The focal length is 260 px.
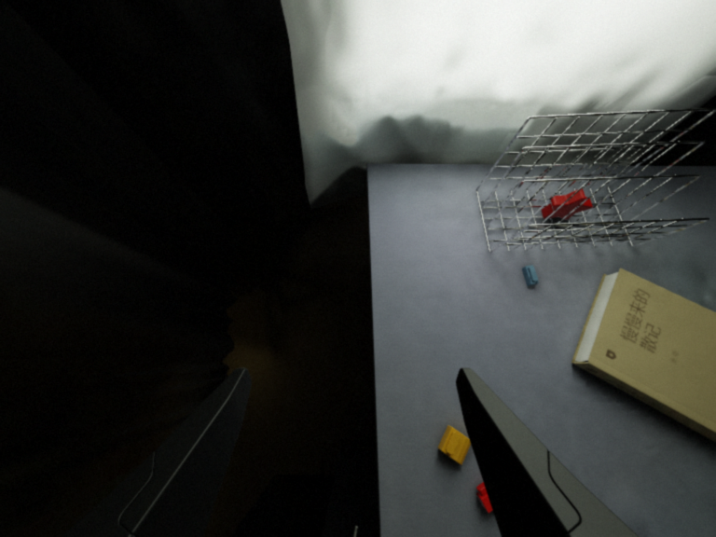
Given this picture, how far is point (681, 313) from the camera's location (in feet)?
1.203

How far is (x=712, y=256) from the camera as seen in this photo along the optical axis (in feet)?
1.399

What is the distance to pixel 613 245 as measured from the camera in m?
0.434

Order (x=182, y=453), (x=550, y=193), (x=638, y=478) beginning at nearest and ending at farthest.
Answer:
(x=182, y=453) < (x=638, y=478) < (x=550, y=193)

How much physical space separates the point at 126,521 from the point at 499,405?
105 mm

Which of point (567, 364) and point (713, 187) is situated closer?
point (567, 364)

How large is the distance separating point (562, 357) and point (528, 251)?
0.168 metres

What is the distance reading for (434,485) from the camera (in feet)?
1.082

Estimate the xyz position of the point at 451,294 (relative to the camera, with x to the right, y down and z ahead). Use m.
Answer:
(0.148, 0.040, 0.409)

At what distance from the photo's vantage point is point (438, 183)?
476mm

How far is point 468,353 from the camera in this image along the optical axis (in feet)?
1.248

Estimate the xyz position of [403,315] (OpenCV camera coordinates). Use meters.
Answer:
(0.069, 0.072, 0.399)

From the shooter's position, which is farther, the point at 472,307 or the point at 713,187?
the point at 713,187

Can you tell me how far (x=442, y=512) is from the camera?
32.1 centimetres

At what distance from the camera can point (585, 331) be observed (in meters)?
0.385

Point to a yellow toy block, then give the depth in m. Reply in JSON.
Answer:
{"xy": [449, 445], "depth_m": 0.326}

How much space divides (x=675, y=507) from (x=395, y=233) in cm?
49.9

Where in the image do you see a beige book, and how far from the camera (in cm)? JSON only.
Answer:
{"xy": [661, 355], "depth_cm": 34.9}

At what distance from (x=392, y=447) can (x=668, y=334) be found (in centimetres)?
41.0

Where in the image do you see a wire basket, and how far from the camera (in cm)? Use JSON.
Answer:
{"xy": [555, 116], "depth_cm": 32.1}
